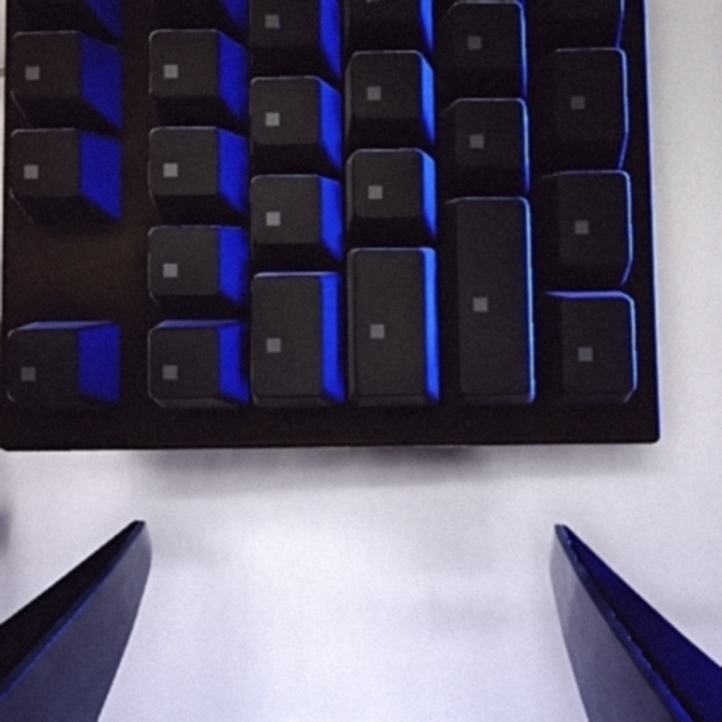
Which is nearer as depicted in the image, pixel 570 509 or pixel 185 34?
pixel 185 34

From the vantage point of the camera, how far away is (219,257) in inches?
3.73

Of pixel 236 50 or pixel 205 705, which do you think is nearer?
pixel 236 50

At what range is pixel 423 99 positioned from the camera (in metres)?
0.096

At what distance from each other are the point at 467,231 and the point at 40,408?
89mm

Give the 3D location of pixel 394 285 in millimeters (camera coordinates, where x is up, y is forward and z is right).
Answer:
(14, 94, 6)

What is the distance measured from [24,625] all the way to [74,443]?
33mm

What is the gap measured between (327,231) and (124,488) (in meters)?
0.092

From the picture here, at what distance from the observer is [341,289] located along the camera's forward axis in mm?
103

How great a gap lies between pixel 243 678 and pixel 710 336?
14.2cm

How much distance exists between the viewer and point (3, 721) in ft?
0.243

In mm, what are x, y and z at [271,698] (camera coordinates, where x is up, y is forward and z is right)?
(-86, 131, -23)

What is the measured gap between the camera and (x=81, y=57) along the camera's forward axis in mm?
96

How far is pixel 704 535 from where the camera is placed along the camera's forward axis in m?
0.118

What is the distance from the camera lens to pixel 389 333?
3.70 inches

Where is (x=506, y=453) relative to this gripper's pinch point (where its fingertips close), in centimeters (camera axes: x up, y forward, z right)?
(1.8, 1.2, 3.8)

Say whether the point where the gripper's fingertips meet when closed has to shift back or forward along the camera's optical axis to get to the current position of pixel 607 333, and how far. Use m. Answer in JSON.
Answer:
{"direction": "back", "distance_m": 0.019}

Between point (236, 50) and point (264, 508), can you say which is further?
point (264, 508)

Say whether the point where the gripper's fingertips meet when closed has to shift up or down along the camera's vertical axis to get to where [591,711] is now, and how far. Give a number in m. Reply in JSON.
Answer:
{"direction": "down", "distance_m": 0.022}

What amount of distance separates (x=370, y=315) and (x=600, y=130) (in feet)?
0.180

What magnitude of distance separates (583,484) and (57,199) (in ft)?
0.419

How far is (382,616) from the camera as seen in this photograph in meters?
0.127

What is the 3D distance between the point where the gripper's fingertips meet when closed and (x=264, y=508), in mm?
30

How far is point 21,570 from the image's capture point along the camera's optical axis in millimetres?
142

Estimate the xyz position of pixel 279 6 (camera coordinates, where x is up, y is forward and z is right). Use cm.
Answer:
(6.7, 9.6, -1.5)
